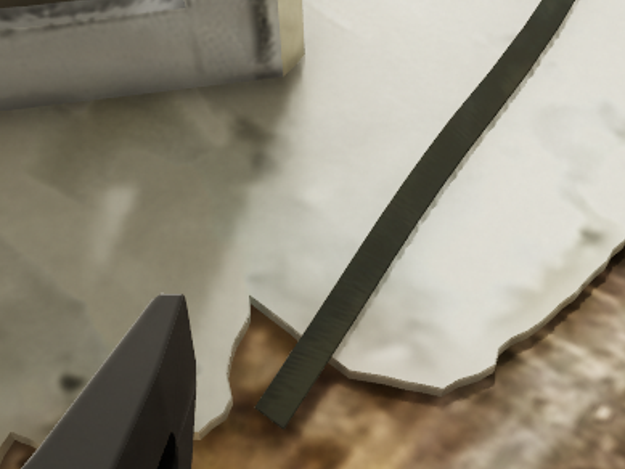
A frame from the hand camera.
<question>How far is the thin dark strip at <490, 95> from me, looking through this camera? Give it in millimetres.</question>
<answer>242</answer>
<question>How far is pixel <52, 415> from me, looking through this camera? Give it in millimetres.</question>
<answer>203</answer>
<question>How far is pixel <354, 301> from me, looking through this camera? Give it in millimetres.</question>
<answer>213</answer>
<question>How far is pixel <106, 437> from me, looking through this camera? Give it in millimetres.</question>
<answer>93</answer>
